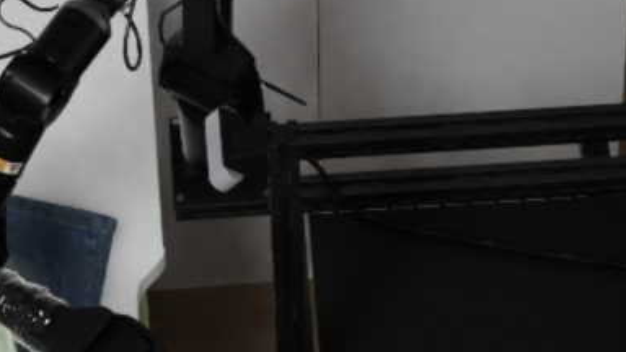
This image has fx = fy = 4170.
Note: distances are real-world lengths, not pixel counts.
<question>What is the Euclidean distance between the spot at 245,316 and the spot at 260,170? Answer in a sentence.</question>
<answer>The distance of the spot at 245,316 from the spot at 260,170 is about 1.31 m.</answer>
<question>What is the distance between the camera and the spot at 287,237? Answer in a sentence.</question>
<answer>The spot at 287,237 sits 4.12 m from the camera.</answer>
<question>What's the 3D distance the spot at 341,334 to the spot at 287,237? Answer in a sentence.</question>
<answer>The distance separating the spot at 341,334 and the spot at 287,237 is roughly 0.32 m.</answer>
<question>The spot at 273,175 — depth? Answer in a sentence.</question>
<answer>The z-distance from the camera to the spot at 273,175 is 4.03 m.</answer>
